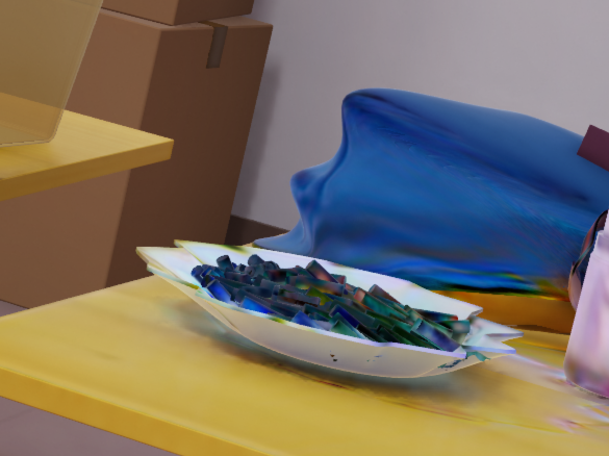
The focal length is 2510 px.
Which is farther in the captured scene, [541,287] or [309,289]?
[541,287]

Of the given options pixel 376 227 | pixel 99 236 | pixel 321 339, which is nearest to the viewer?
pixel 321 339

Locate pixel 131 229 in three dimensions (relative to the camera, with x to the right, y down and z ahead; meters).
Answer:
(-0.235, 0.002, 3.414)

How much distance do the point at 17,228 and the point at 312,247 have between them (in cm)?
194.5

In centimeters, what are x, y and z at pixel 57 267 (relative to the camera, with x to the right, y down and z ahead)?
(-33.5, 5.3, 340.4)

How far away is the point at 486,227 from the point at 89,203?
1.910 meters

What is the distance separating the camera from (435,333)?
4.357ft

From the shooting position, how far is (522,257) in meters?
1.510

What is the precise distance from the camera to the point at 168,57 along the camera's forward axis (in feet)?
11.048

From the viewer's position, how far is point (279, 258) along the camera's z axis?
146.2 centimetres

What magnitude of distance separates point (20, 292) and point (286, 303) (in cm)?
210.9

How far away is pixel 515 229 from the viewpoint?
1.513 meters

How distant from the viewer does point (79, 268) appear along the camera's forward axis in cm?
339.3

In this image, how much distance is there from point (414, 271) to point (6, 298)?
78.81 inches

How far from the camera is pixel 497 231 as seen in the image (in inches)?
59.52

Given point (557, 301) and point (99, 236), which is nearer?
point (557, 301)

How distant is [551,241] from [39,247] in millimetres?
1963

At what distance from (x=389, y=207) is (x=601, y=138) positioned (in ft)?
0.513

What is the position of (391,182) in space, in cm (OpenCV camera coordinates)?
(5.3, -2.7, 151.2)

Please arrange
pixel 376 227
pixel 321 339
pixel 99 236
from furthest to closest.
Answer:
1. pixel 99 236
2. pixel 376 227
3. pixel 321 339

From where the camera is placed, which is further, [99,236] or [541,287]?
[99,236]

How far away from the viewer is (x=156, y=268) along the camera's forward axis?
4.433 feet

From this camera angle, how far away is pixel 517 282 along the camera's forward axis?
1.504m
